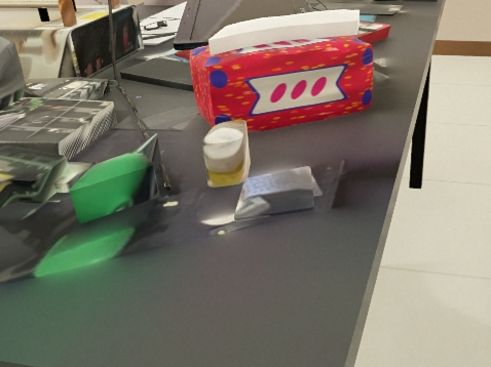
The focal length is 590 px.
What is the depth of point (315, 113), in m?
0.653
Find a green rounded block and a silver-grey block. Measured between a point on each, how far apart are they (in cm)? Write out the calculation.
Green rounded block: at (111, 194), depth ≈ 48.3 cm
Silver-grey block: at (287, 192), depth ≈ 50.4 cm
Difference across the image ≈ 14.3 cm
Depth difference = 50.4 - 48.3 = 2.1 cm
Distance = √(difference across the image² + depth difference²) = √(14.3² + 2.1²) = 14.5 cm
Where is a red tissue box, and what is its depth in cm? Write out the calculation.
Location: (287, 63)
Opposite edges: (193, 87), (372, 53)
Span in the image = √((372 - 193)² + (87 - 53)²) = 182 px
Physical span ≈ 20.0 cm
Depth = focal length × physical span / span in the image = 590 × 20.0 / 182 = 64.8 cm
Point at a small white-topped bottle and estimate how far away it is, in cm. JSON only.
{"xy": [223, 140], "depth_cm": 50.9}
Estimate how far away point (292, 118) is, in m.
0.646
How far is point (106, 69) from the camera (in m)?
0.841
